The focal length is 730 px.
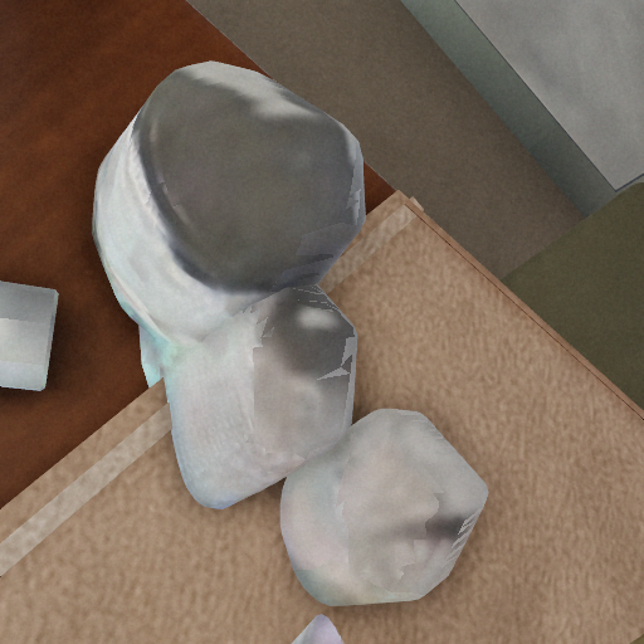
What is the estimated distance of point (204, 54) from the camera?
0.837ft

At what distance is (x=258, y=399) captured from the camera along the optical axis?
191 mm

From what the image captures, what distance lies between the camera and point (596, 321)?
726mm

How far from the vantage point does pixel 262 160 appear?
17.4 centimetres

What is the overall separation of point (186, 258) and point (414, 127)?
118.5cm

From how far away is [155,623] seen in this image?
196mm

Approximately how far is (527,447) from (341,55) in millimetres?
1156

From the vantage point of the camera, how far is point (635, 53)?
1.126m

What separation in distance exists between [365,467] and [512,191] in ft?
4.014

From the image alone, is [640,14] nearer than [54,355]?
No

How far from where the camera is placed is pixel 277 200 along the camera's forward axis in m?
0.176

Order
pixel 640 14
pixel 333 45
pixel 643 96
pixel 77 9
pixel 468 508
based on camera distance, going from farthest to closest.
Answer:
pixel 333 45 → pixel 643 96 → pixel 640 14 → pixel 77 9 → pixel 468 508

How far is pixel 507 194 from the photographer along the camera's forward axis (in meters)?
1.340

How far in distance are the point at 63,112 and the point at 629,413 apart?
22.5cm

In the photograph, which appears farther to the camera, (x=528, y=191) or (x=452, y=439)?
(x=528, y=191)

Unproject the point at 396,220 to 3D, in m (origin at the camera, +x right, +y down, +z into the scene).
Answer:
(0.027, -0.036, 0.261)

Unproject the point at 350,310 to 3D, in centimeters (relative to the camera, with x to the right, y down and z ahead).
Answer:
(0.9, -0.4, 24.4)

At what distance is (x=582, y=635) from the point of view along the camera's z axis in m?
0.241

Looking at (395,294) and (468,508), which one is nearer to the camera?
(468,508)

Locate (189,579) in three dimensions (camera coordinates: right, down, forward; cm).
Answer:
(-3.7, 7.1, 20.2)

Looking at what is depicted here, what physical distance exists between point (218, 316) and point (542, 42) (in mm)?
1194

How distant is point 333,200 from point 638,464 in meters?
0.164

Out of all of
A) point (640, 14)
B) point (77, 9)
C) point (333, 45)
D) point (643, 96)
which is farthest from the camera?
point (333, 45)
